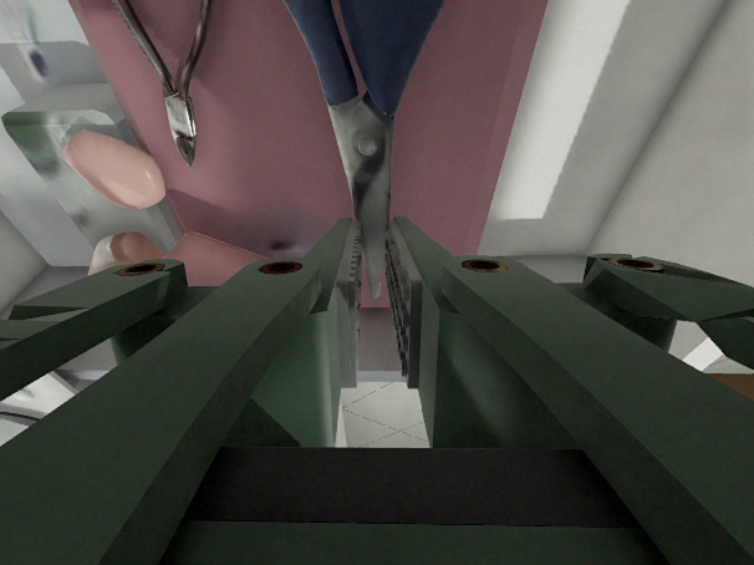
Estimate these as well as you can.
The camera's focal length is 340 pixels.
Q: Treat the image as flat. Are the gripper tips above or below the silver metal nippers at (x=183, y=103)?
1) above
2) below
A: 2) below
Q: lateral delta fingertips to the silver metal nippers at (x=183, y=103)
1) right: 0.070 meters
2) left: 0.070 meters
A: 2) left: 0.070 meters
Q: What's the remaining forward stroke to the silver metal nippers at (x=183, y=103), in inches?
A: 0.6 inches
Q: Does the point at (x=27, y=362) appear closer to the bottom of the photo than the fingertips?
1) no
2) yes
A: 2) yes
